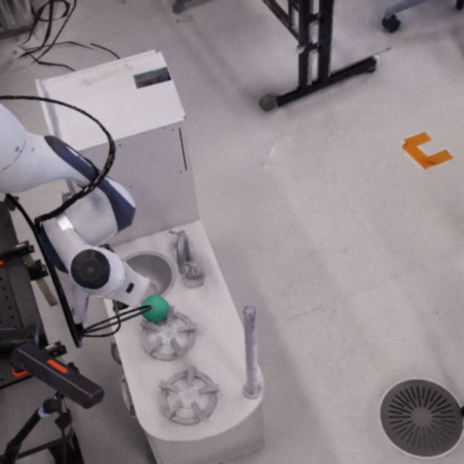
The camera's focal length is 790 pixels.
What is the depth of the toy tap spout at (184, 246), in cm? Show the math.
Physical span ≈ 10.4 cm
Opposite edges: (184, 231), (184, 274)
Apparent span = 274 - 231 = 43 px
Distance = focal length · physical span / apparent span = 790 · 10.4 / 43 = 191.1 cm
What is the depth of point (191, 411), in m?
1.788
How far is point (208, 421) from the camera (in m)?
1.777
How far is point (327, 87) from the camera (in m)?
2.882
